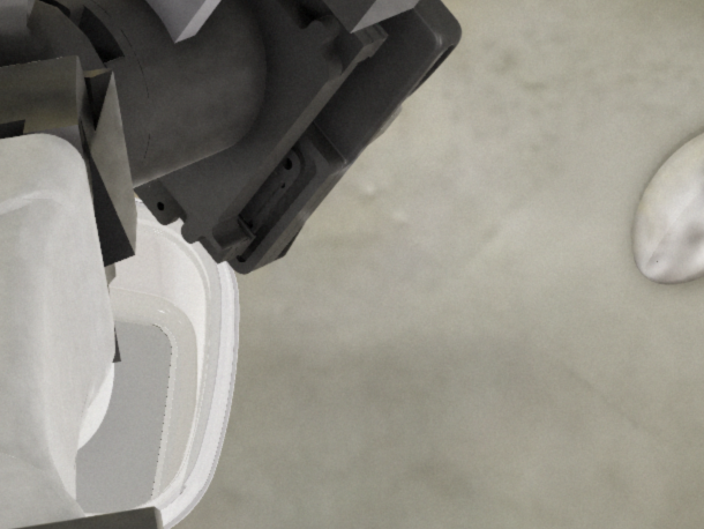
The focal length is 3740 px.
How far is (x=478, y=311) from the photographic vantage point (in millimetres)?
1207

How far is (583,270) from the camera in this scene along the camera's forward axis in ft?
3.965

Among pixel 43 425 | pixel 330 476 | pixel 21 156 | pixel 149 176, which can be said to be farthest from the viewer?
pixel 330 476

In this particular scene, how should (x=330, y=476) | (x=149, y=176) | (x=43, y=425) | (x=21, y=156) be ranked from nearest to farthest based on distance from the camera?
(x=43, y=425) < (x=21, y=156) < (x=149, y=176) < (x=330, y=476)

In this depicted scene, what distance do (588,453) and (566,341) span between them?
0.123ft

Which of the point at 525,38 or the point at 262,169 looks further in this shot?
the point at 525,38

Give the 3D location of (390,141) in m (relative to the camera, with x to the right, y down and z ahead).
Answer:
(0.013, -0.040, 1.223)

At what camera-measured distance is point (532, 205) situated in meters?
1.215

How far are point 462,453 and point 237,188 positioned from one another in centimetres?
24.3

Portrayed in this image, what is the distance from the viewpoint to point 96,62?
2.984 feet

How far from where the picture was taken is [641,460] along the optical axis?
1.192m

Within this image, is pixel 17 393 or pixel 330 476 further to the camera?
pixel 330 476

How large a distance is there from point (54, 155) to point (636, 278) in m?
0.447

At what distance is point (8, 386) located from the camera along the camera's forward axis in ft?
2.280

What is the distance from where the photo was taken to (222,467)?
3.919 ft

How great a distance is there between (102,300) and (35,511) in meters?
0.158

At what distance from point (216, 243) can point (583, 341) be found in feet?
0.809

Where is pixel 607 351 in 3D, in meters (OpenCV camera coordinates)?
(0.082, 0.028, 1.202)

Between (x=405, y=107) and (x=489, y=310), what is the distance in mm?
74

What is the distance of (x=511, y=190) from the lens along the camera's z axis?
121.7cm

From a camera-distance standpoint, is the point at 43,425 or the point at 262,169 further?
the point at 262,169

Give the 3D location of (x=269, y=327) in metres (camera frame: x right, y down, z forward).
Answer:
(-0.027, 0.020, 1.208)

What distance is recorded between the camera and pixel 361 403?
119.9cm
